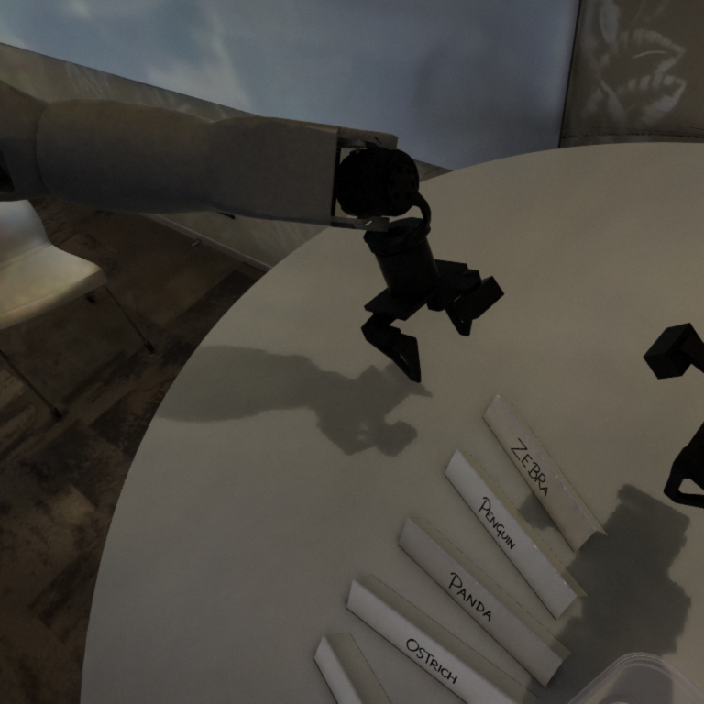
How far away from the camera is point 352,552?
67.5 cm

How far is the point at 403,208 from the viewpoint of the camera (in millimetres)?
571

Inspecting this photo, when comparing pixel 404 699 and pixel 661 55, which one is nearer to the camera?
pixel 404 699

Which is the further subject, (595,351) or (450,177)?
(450,177)

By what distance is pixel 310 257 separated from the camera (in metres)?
1.036

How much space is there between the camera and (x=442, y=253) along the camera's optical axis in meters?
0.997

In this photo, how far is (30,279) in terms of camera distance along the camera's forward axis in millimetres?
2101

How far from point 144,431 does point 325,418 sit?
1547 millimetres

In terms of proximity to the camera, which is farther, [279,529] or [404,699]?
[279,529]

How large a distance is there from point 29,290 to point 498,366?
180.5 centimetres

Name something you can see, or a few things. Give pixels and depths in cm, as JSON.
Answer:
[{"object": "white chair", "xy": [22, 282], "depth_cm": 209.5}]

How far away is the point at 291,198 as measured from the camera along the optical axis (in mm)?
544

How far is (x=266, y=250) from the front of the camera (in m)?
2.538

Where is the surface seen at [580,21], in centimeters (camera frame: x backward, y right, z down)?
(-115.4, 45.1, -65.1)

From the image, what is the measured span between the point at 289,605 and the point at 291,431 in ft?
0.752

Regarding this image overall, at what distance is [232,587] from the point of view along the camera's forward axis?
66.7 cm

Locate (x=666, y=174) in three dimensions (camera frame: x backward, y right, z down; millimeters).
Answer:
(-1058, 569, -321)

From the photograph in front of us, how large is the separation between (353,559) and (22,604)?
158.7 cm
